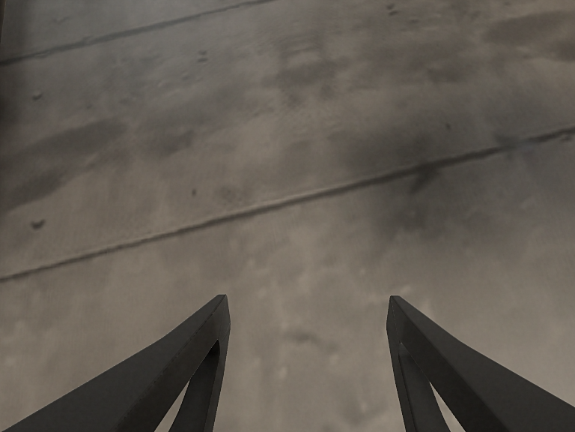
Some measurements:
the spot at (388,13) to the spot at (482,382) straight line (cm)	27.9
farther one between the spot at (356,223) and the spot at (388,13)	spot at (388,13)
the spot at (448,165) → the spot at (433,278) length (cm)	7.7
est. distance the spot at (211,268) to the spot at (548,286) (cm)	20.5
